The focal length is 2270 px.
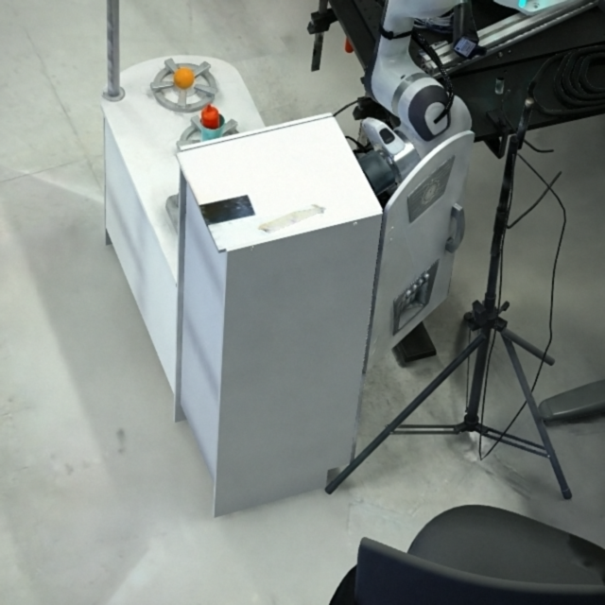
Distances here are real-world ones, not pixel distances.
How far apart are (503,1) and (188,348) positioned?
2.997 feet

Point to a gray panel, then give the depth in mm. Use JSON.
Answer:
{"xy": [362, 390], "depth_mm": 4380}

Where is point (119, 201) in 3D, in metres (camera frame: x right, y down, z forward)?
(-0.381, -0.209, 4.713)

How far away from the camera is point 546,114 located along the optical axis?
14.185 feet

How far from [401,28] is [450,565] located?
0.964 meters

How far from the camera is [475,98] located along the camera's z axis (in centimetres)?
434.6

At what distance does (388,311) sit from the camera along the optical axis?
4.248m

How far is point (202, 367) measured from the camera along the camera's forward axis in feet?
14.297

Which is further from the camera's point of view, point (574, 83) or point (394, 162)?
point (574, 83)

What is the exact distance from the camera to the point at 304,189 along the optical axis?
400.2 cm

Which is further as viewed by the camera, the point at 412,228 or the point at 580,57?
the point at 580,57

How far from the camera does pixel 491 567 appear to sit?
3.931 m

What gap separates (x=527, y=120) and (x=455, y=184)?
239 millimetres

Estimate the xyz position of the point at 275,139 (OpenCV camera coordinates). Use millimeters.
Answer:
(-48, -293, 4074)

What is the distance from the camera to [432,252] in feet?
13.990

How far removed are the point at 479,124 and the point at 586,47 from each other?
11.89 inches

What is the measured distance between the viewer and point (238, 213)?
3957 millimetres

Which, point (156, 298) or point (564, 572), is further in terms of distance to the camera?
point (156, 298)
